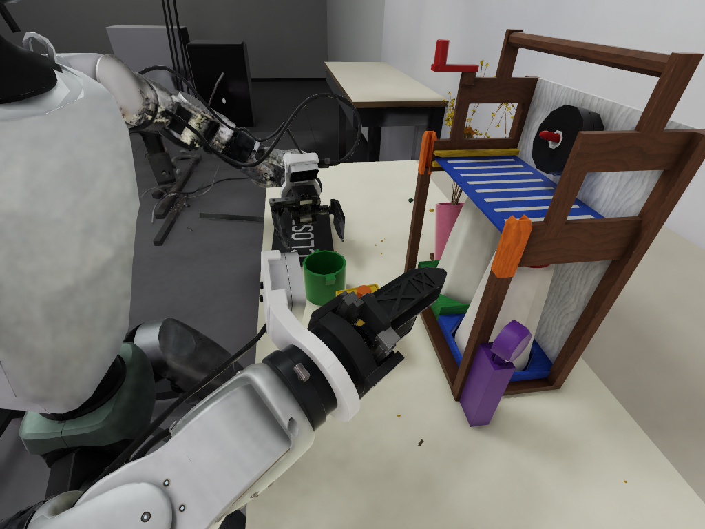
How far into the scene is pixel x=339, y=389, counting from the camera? Approximately 198 millimetres.
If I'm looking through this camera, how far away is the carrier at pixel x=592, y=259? Approximately 291 millimetres.
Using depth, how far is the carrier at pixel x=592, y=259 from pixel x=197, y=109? Approximately 533 millimetres.
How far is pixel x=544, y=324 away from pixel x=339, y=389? Approximately 311 millimetres.
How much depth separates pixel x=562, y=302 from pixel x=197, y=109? Approximately 146 millimetres.
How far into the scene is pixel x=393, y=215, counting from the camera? Approximately 706 millimetres.
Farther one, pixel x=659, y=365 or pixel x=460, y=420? Pixel x=659, y=365.
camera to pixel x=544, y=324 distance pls Approximately 409 millimetres.
